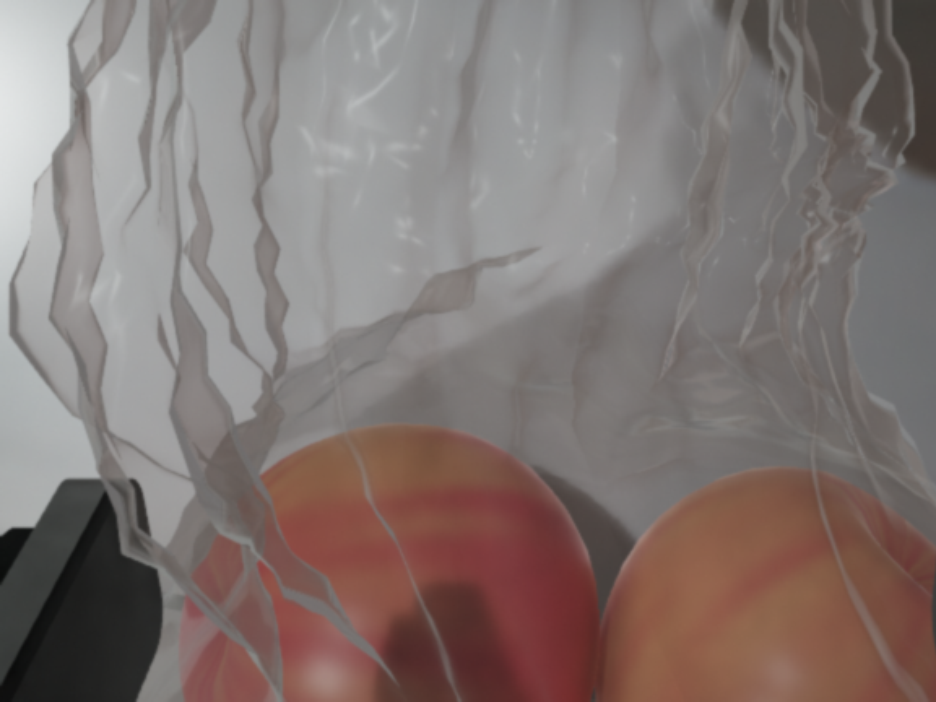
Question: Camera-to-point (0, 86) range, in cm?
Answer: 29.0 cm

Question: In this picture, point (0, 86) is left of the gripper or right?
Answer: left

Question: Where does point (0, 86) lie vertically with respect to the gripper's line of approach, according to the wrist camera, in cm?
Answer: 0.2 cm up

